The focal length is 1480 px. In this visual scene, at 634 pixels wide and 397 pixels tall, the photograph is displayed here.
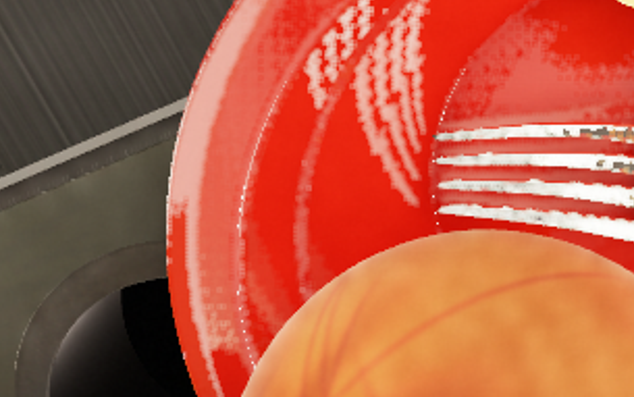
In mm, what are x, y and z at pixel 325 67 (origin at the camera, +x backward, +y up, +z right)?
(-253, 22, 1)

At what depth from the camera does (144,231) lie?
0.322 metres

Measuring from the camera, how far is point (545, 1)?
28.2 centimetres

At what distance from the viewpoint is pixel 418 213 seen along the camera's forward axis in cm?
30.1

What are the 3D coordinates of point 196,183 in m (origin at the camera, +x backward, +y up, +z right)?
(-0.257, 0.003, -0.021)

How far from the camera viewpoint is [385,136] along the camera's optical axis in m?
0.284

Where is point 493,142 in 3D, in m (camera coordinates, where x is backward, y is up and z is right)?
(-0.296, 0.011, 0.036)

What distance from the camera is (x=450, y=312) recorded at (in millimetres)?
150

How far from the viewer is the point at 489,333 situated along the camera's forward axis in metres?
0.147

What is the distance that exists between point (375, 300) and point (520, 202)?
0.488ft

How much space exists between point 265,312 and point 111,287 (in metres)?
0.068

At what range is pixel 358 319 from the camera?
6.09 inches

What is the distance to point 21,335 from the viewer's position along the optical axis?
1.114 feet

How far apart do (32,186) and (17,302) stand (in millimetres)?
26

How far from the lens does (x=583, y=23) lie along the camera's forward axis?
282mm

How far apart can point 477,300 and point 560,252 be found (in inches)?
0.58
